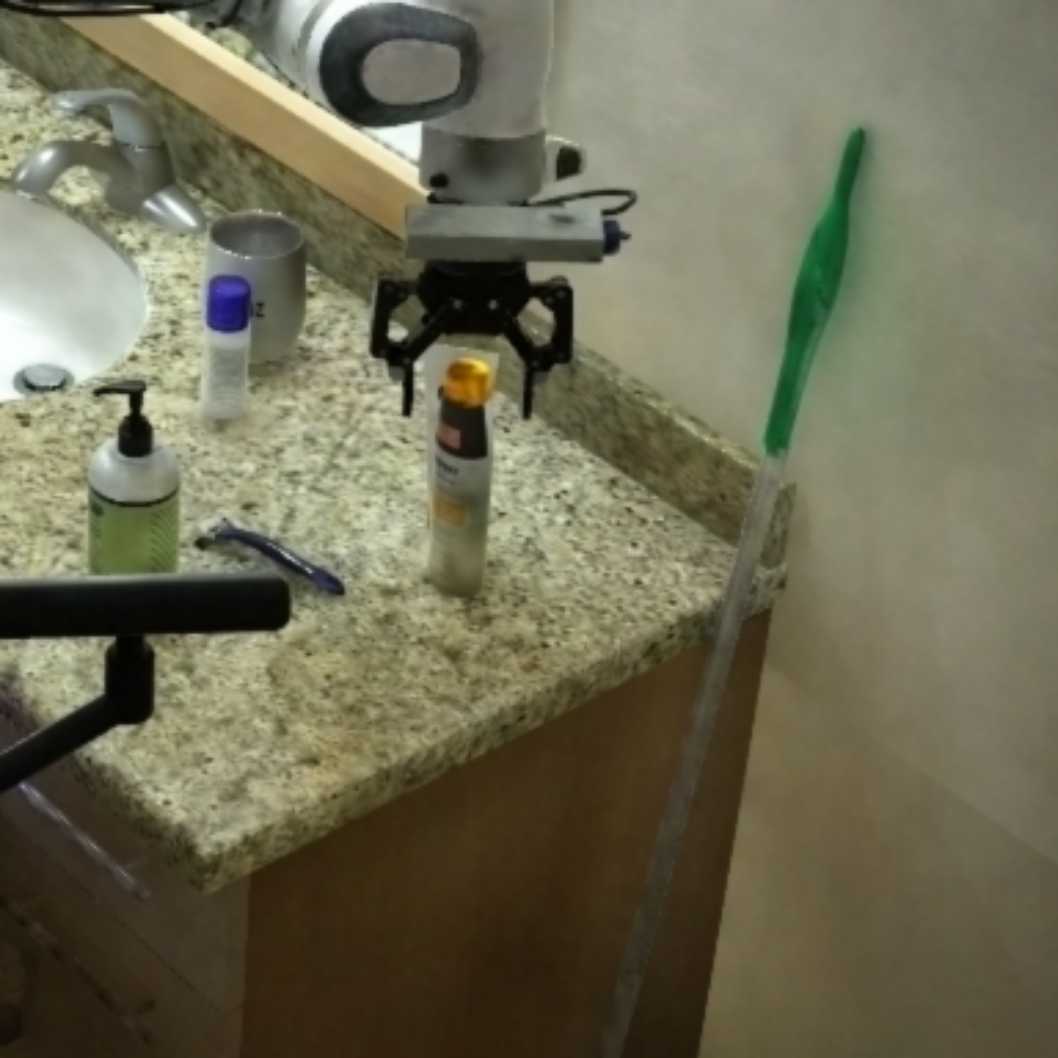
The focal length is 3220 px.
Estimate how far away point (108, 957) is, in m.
2.397
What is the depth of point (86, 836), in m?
2.301
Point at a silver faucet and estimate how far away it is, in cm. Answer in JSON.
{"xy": [147, 180], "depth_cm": 284.1}
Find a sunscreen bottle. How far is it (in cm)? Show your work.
Pixel: (450, 469)
Opposite edges: (429, 496), (490, 499)
Size in pixels = √((490 - 429)² + (499 - 496)²) = 61 px
Real size ≈ 4.6 cm
Distance from the camera = focal length · real size / size in pixels = 3220 · 4.6 / 61 = 242.8 cm
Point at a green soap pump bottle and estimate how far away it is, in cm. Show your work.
Pixel: (122, 486)
Opposite edges: (88, 505), (179, 505)
Size in pixels = 179 - 88 = 91 px
Real size ≈ 6.6 cm
Distance from the camera = focal length · real size / size in pixels = 3220 · 6.6 / 91 = 233.5 cm
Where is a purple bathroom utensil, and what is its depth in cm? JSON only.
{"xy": [265, 544], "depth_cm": 242.6}
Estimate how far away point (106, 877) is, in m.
2.357
